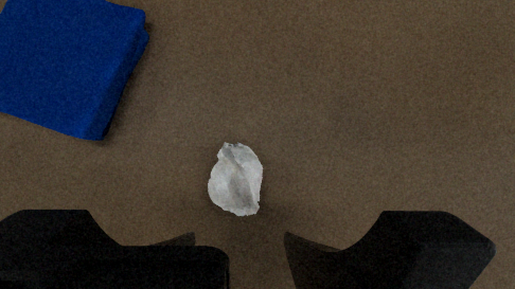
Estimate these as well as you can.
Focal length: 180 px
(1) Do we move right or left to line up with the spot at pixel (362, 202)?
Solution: Right
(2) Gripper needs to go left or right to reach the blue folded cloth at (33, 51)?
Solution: Left
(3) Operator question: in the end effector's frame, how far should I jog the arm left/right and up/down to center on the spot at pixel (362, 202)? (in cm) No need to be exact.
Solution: Right: 16 centimeters / down: 3 centimeters
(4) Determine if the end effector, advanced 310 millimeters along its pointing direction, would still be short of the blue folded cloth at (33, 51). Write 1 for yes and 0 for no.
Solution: 0
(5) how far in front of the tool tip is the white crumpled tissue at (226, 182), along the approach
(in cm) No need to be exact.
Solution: 7 centimeters
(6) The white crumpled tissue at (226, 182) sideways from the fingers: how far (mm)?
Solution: Left: 16 millimeters
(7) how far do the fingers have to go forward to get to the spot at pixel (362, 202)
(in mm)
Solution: 75 millimeters
